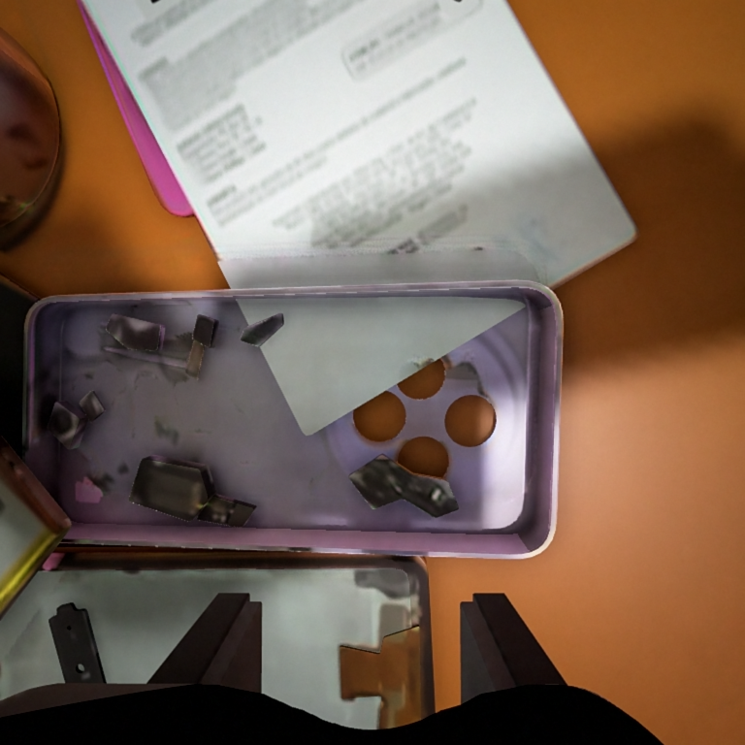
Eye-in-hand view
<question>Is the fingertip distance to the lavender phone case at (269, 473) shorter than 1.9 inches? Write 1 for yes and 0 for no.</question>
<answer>0</answer>
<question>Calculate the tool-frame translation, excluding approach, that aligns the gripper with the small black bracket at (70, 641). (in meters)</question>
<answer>Left by 0.108 meters, down by 0.037 meters.</answer>
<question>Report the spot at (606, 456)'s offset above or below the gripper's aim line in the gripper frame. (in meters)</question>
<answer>Up by 0.033 meters.</answer>
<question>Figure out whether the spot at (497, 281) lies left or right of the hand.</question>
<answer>Right.</answer>
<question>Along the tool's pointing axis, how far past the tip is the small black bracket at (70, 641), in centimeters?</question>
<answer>5.7 centimeters.</answer>
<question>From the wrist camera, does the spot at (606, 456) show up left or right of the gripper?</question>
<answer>Right.</answer>
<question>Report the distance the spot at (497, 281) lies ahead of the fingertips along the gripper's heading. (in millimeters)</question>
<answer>31 millimeters.</answer>
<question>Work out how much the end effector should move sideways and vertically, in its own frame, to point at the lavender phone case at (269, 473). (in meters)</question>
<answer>Left by 0.035 meters, up by 0.025 meters.</answer>
